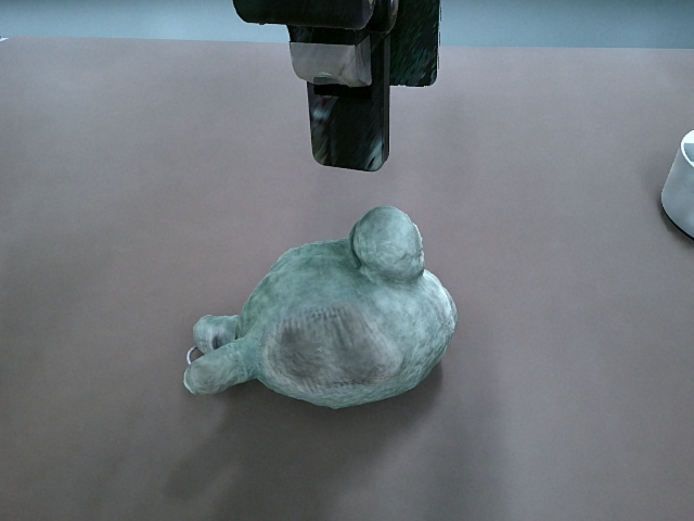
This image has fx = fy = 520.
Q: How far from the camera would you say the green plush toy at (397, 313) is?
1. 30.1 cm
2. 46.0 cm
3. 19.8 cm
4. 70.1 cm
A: 3
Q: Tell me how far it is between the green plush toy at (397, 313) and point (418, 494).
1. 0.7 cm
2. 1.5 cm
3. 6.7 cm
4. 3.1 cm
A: 3
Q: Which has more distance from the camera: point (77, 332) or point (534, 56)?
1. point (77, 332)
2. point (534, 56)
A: 2
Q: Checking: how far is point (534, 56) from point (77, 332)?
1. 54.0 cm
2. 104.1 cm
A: 1
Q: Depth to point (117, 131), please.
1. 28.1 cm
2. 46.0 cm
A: 2
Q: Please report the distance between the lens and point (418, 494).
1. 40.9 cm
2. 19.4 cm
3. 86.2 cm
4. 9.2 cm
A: 2
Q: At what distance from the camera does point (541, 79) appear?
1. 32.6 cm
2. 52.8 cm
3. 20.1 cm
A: 2
